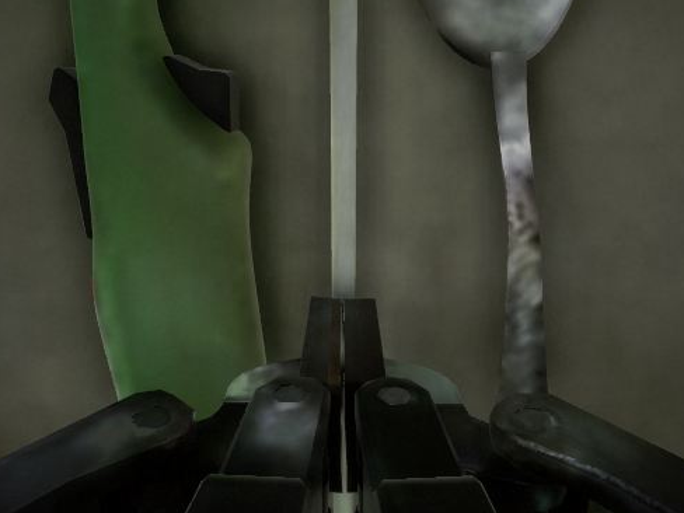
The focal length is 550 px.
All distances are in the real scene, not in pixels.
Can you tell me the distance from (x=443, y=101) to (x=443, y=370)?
0.074 m

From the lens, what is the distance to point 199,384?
136mm

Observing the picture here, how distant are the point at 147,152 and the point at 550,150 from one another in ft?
0.310

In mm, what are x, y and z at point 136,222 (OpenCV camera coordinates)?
(-45, -8, 122)

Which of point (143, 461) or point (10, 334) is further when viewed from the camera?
point (10, 334)

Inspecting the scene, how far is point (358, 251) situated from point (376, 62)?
47 millimetres

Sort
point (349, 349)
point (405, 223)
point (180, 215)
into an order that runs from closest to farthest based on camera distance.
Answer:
point (349, 349) → point (180, 215) → point (405, 223)

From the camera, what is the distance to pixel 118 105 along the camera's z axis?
11.4 centimetres

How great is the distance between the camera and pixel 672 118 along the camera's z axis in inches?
5.20

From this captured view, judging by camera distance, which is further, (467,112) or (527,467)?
(467,112)

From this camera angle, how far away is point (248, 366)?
0.447 feet

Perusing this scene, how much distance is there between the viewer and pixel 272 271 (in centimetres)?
14.8

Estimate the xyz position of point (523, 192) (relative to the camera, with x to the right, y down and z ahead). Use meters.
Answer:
(0.039, -0.014, 0.119)

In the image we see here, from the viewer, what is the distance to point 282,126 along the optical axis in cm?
13.5

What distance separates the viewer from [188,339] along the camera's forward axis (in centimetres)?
13.2

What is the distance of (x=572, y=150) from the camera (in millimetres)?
135

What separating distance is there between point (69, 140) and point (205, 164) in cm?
3.1

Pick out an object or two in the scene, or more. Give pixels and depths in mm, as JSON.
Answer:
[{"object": "wooden skewer", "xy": [345, 77], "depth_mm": 109}]
